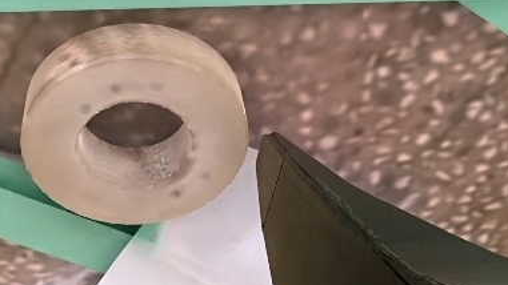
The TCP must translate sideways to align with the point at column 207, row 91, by 19 mm right.
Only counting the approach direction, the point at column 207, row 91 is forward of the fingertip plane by 5 mm.
